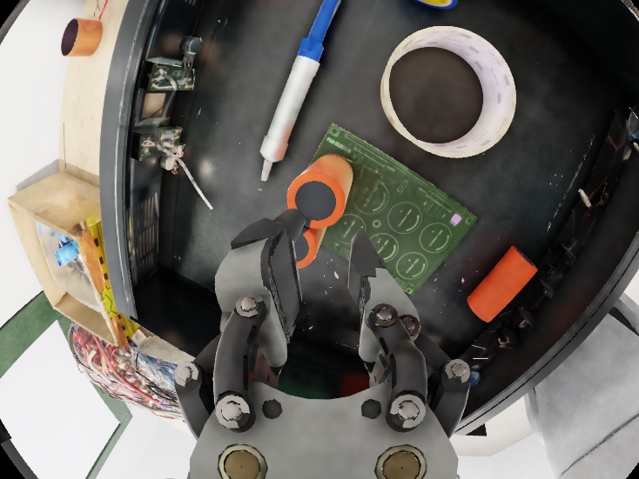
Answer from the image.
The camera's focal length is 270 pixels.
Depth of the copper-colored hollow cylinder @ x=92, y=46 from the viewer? 18.1 centimeters
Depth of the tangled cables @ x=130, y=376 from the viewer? 37.4 centimeters
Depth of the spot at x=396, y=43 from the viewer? 16.0 centimeters
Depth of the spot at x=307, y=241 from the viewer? 16.7 centimeters
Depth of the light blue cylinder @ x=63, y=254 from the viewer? 27.6 centimeters
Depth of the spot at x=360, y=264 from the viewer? 10.8 centimeters
